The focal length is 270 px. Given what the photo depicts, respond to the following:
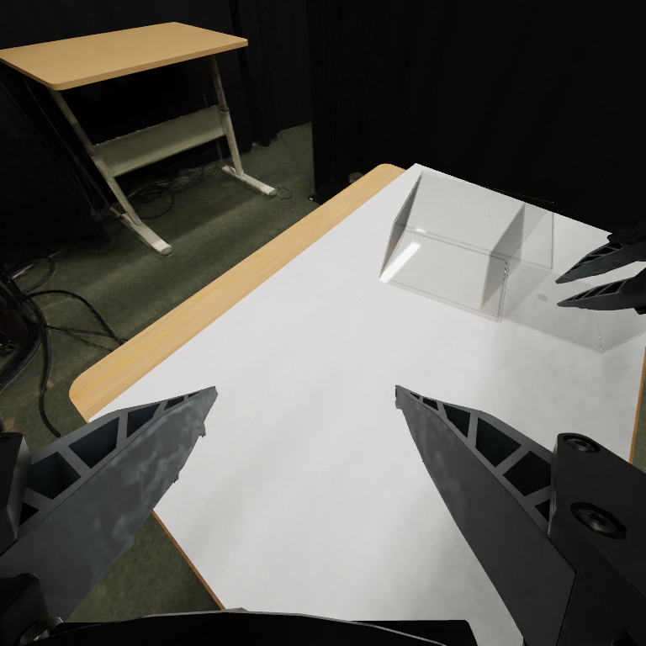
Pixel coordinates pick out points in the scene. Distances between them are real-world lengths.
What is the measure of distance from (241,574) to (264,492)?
6.4cm

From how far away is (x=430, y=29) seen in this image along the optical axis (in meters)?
1.188

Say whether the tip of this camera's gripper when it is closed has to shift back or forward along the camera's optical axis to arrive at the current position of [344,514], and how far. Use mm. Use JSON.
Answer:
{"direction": "forward", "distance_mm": 146}

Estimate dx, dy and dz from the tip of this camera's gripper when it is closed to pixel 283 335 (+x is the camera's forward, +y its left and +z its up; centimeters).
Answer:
(26.3, 4.8, 1.9)

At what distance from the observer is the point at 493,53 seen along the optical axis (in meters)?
1.110

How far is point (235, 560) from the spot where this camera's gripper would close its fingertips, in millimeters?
232

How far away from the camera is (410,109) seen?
142.9cm

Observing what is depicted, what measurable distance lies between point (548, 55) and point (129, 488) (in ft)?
5.472

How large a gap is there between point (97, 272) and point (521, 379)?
1793 mm

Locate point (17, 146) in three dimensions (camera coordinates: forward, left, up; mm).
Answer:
(1046, 1181, 681)

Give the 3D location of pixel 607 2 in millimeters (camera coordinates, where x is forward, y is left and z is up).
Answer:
(867, -911, 1027)

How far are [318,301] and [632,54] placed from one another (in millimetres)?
1408

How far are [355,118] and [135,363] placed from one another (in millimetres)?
1796

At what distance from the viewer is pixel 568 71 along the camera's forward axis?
3.300ft

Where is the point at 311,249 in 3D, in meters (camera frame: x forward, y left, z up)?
(0.489, 0.020, 0.133)

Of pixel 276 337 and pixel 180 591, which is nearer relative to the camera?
pixel 276 337

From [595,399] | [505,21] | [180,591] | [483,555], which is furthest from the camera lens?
[505,21]

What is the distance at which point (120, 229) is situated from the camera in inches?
62.76

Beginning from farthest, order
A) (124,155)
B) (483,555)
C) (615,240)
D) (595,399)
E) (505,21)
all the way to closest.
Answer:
(124,155) → (505,21) → (595,399) → (615,240) → (483,555)

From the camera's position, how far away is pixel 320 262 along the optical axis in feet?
1.545

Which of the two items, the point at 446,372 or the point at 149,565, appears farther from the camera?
the point at 149,565

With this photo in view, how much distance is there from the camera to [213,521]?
265 millimetres

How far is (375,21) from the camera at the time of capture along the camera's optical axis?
1.310 meters

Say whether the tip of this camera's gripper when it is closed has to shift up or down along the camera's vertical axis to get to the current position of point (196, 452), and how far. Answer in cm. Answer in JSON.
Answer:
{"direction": "down", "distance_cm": 10.7}

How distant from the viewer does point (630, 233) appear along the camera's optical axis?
11.20 inches

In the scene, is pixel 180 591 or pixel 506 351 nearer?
pixel 506 351

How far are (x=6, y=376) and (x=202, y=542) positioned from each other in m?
1.374
